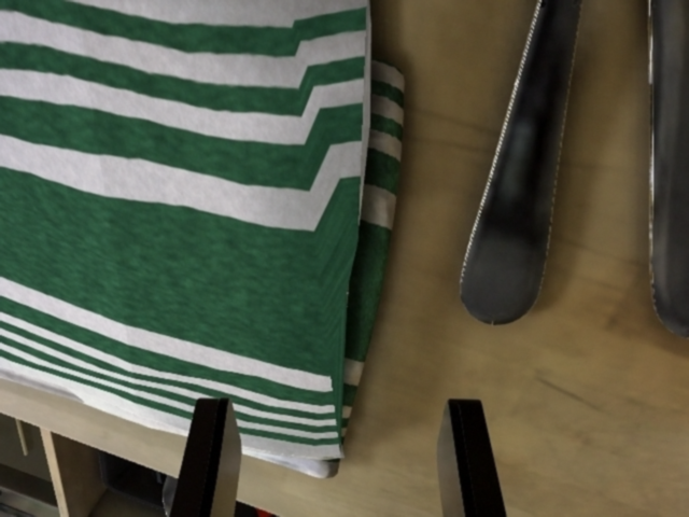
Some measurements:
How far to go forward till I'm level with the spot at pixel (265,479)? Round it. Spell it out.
Six centimetres.

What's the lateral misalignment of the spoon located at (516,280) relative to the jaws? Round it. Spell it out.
Right five centimetres.

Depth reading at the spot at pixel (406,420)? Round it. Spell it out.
Twenty centimetres.

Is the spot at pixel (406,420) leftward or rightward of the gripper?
Right.

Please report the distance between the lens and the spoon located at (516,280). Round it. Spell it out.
Sixteen centimetres.

